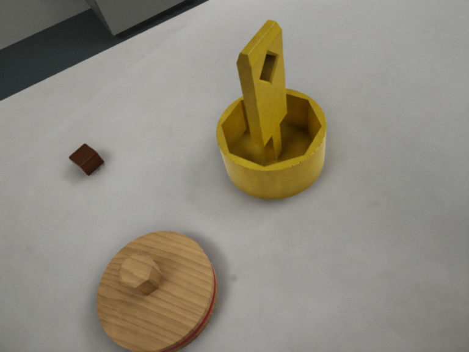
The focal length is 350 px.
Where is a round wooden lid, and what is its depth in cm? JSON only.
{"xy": [154, 267], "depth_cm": 16.6}
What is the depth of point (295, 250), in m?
0.20
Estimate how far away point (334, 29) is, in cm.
30.4
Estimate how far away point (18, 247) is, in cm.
23.2
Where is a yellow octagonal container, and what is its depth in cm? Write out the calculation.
Location: (286, 159)
Edges: (216, 140), (306, 94)
Span in the image = √((306 − 216)² + (140 − 94)²) = 101 px
Actual span ≈ 6.3 cm
Depth = focal length × actual span ÷ span in the image = 350 × 6.3 ÷ 101 = 21.8 cm
